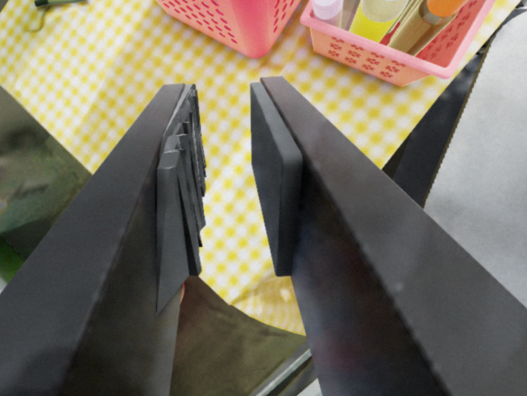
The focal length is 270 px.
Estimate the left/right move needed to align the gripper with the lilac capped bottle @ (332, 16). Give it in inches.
4 right
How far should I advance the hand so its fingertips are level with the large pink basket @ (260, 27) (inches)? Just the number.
8
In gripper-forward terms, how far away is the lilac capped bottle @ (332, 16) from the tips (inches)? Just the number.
7
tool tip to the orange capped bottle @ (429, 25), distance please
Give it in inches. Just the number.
8
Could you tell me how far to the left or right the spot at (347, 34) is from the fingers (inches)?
4 right
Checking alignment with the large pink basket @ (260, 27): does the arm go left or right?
right
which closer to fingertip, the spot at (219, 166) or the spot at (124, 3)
spot at (219, 166)
